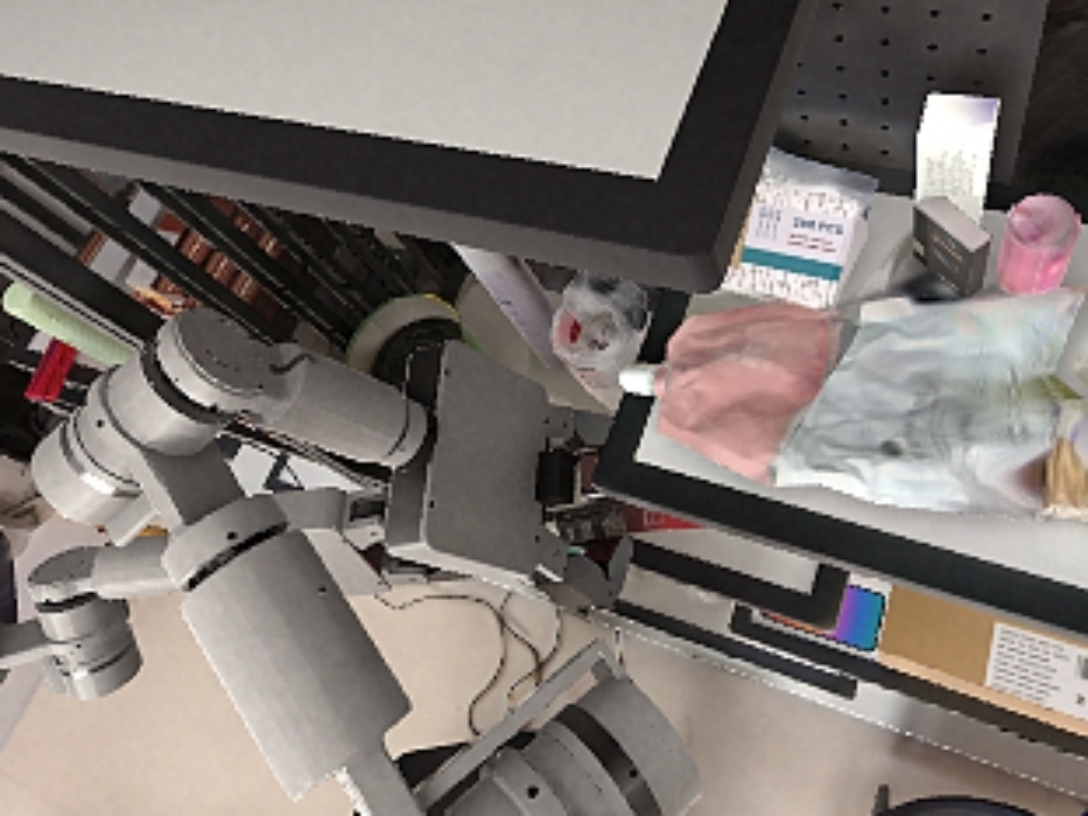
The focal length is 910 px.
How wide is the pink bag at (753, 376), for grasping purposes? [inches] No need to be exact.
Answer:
The true width of the pink bag at (753, 376) is 4 in.
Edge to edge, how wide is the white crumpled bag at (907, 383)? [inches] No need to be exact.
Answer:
The true width of the white crumpled bag at (907, 383) is 6 in.
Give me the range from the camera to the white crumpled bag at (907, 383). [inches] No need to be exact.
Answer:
The depth of the white crumpled bag at (907, 383) is 24 in.
